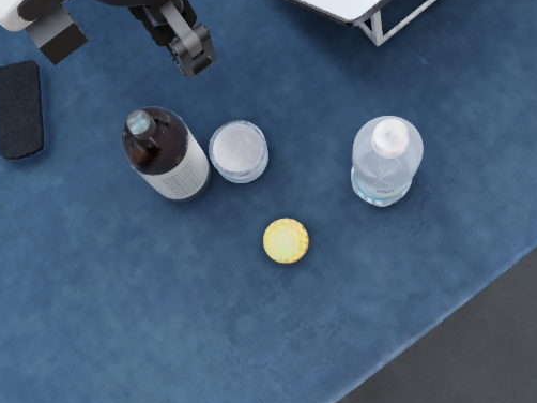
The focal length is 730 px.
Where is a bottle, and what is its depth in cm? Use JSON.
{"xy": [174, 164], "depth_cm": 68.3}
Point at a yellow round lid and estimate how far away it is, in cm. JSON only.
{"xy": [289, 237], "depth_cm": 77.7}
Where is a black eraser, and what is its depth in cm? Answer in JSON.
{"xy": [15, 120], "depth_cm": 83.9}
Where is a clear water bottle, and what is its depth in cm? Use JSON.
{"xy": [384, 180], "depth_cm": 65.1}
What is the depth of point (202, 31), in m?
0.467
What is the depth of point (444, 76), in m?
0.784
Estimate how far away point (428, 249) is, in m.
0.758
